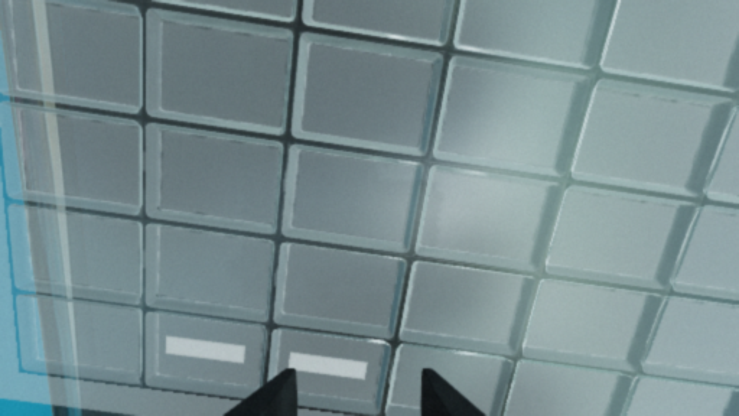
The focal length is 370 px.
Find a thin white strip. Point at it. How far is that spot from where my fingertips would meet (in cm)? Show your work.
Where the fingertips would meet: pixel (359, 388), depth ≈ 10.5 cm
Thin white strip: pixel (220, 348), depth ≈ 12.2 cm
Ahead = object depth - fingertip depth = 12.2 - 10.5 = 1.7 cm
Right of the fingertips ≈ -4.7 cm
Down from the fingertips ≈ -0.5 cm
Distance = √(ahead² + right² + down²) = √(1.7² + (-4.7)² + (-0.5)²) = 5.0 cm
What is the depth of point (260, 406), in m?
0.075
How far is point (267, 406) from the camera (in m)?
0.076
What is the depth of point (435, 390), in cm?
8.4
